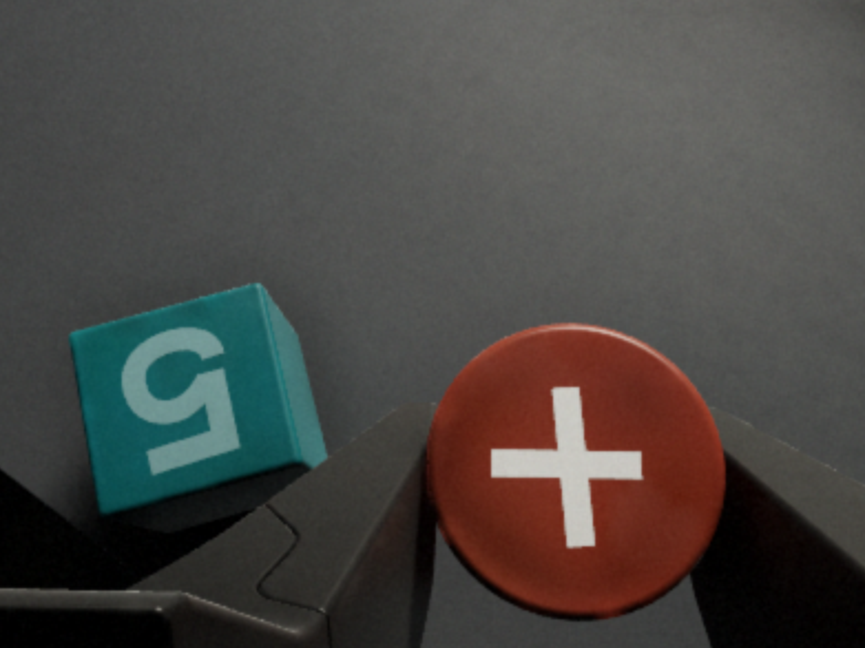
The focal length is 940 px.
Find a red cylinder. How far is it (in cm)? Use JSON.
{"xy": [589, 529], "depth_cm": 8.8}
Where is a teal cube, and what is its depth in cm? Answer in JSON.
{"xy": [149, 390], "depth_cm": 13.8}
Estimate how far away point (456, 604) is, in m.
0.16
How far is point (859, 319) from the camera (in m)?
0.17
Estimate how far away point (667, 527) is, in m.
0.09
